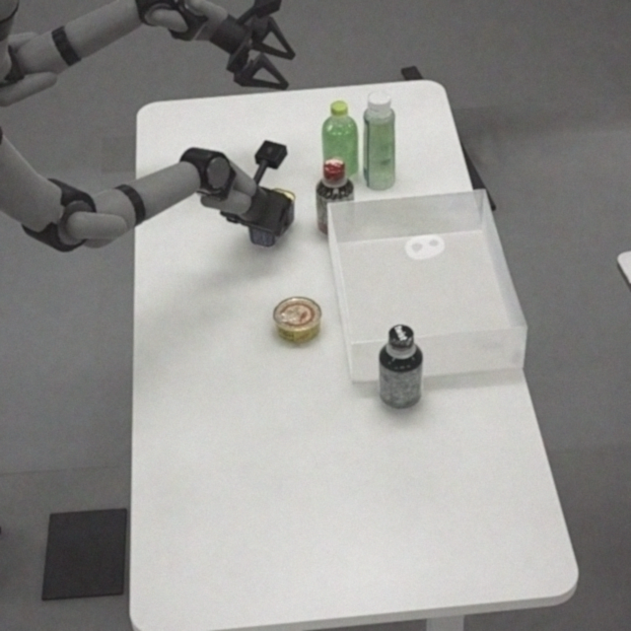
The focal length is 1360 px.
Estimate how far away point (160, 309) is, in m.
2.177
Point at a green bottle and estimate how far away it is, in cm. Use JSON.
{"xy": [374, 179], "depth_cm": 235.7}
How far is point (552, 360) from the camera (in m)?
3.161
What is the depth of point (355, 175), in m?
2.388
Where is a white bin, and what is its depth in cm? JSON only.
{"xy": [390, 273], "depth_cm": 221.5}
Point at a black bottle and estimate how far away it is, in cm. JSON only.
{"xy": [403, 366], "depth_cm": 193.5}
